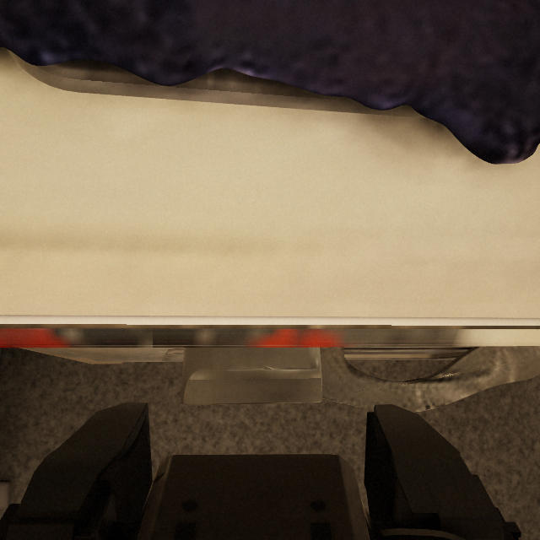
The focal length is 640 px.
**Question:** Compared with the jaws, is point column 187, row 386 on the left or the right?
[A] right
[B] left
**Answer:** [B]

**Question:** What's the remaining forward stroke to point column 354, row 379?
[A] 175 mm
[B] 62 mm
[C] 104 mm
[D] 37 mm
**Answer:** [C]

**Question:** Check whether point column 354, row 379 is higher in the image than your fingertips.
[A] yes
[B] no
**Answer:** [A]

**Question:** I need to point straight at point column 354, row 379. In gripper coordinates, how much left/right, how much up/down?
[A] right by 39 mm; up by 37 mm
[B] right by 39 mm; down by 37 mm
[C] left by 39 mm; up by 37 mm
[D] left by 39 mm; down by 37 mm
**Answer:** [B]

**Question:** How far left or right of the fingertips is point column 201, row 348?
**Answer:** left by 15 mm

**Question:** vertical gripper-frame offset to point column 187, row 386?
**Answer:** up by 9 mm

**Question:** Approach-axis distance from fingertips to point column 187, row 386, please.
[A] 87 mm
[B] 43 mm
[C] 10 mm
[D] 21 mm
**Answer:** [C]

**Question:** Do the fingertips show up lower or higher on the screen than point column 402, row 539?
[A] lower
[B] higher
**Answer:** [B]

